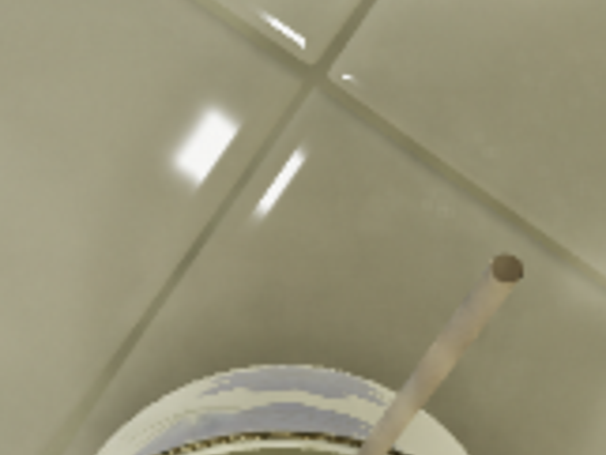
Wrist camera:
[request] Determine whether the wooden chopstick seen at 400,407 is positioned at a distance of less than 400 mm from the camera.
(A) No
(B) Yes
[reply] B
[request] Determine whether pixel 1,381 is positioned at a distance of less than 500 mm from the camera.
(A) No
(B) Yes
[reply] B
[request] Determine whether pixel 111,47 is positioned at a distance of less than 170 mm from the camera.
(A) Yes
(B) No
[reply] B
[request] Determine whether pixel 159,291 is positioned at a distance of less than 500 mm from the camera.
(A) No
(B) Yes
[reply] B
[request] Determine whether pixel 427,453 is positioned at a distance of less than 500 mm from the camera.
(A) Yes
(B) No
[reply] A
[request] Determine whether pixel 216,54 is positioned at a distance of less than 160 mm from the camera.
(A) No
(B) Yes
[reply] A
